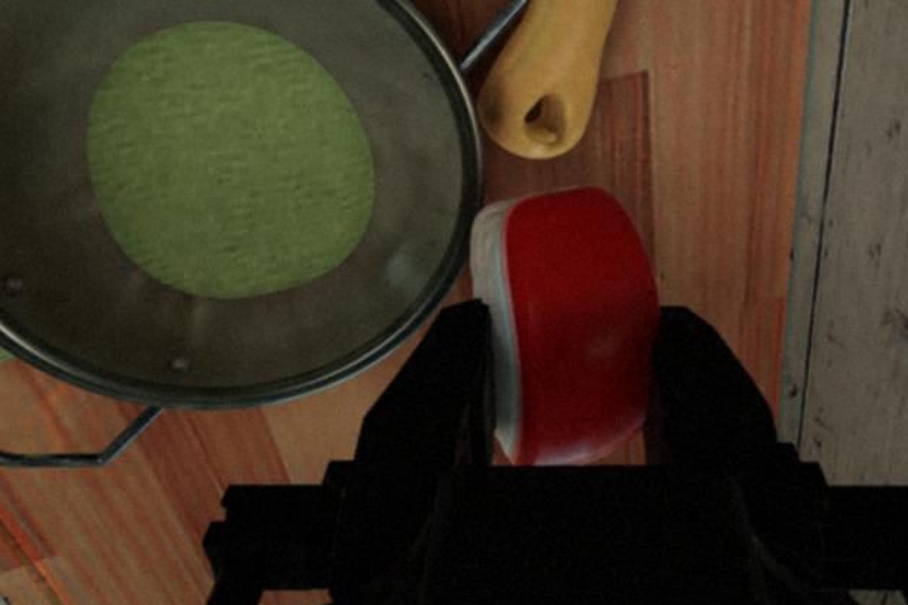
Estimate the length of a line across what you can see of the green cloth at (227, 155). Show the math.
Actual size ≈ 6.0 cm
Endpoints: (194, 21), (262, 294)
Size in pixels = √((262 − 194)² + (294 − 21)²) = 281 px
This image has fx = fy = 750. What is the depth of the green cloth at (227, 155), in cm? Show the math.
Depth = focal length × actual size ÷ size in pixels = 750 × 6.0 ÷ 281 = 16.0 cm
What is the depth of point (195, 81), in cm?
15.2
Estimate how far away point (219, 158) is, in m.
0.159
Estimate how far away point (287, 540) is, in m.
0.099
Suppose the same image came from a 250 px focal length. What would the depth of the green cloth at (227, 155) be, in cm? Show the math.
Depth = focal length × actual size ÷ size in pixels = 250 × 6.0 ÷ 281 = 5.3 cm
